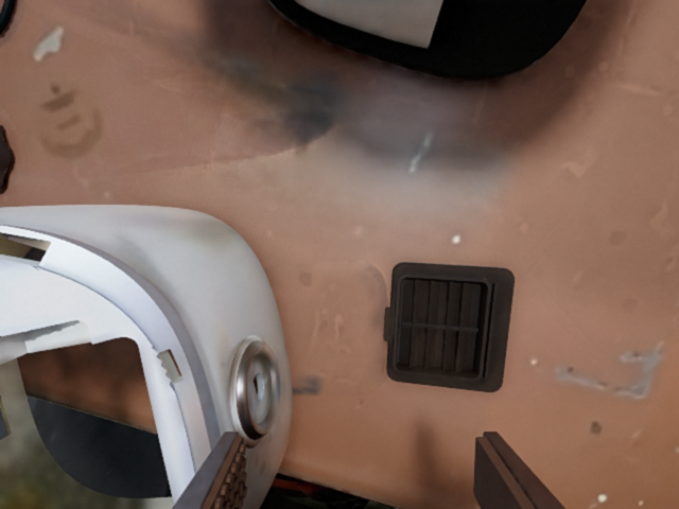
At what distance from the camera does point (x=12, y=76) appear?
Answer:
Around 8.7 inches.
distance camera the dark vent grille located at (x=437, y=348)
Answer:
Around 8.0 inches.
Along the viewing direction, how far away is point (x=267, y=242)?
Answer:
Around 8.3 inches.
